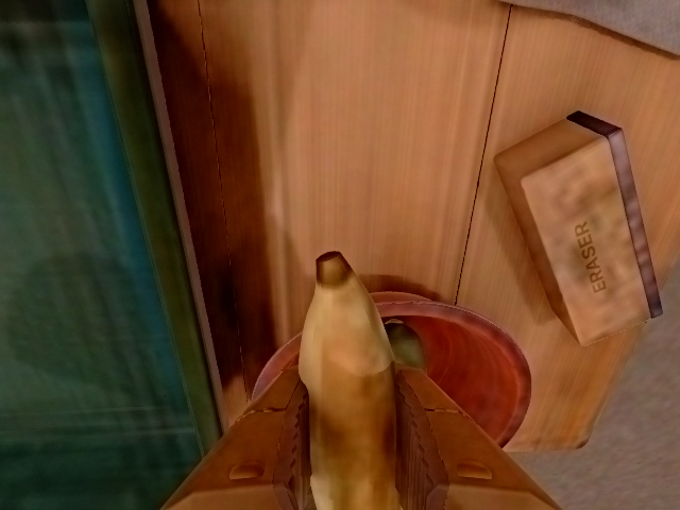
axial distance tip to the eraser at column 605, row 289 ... 0.091 meters
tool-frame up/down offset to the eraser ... up: 0.011 meters
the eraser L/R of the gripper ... right
